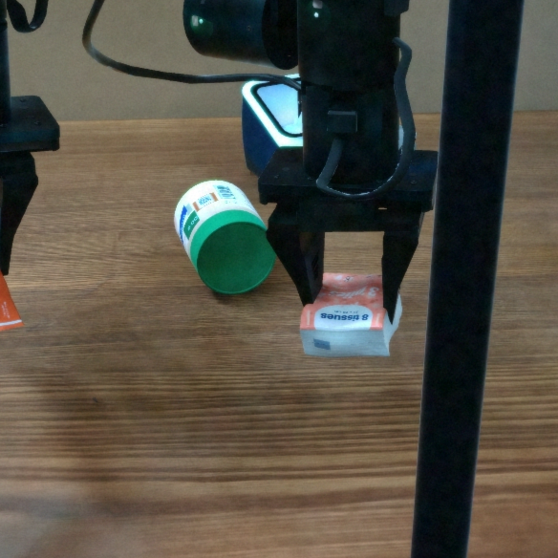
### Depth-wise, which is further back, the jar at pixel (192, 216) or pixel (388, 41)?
the jar at pixel (192, 216)

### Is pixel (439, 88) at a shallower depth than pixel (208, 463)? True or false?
false

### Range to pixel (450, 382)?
40.5 cm

